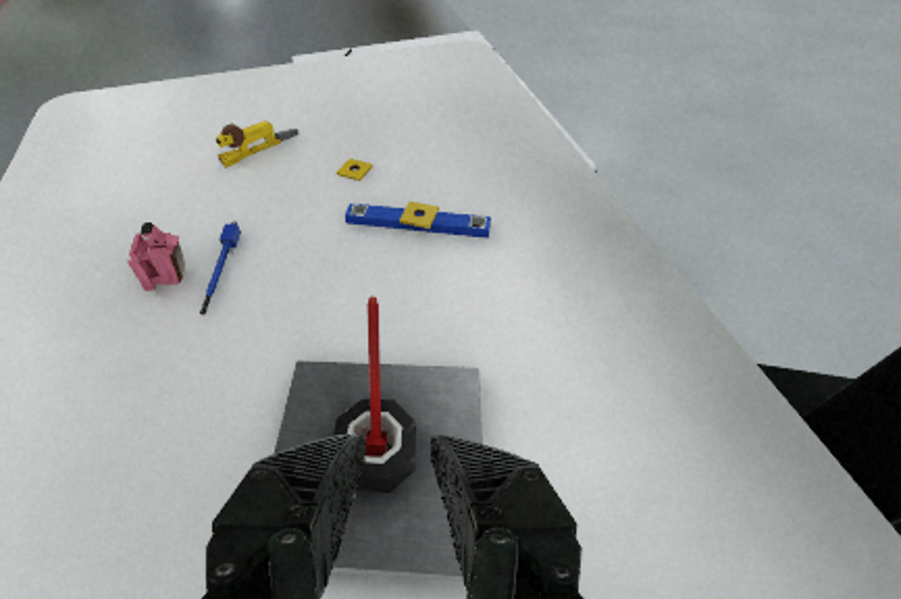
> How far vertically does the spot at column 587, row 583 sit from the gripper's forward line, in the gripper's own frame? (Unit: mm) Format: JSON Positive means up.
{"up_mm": -93}
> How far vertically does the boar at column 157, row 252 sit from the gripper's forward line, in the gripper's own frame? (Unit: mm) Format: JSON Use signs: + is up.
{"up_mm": 80}
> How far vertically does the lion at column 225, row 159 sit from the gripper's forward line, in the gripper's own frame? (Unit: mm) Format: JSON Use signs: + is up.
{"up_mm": 178}
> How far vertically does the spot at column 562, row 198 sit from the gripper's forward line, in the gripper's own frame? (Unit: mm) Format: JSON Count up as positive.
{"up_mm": 131}
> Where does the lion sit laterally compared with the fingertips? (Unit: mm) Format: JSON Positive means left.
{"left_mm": 183}
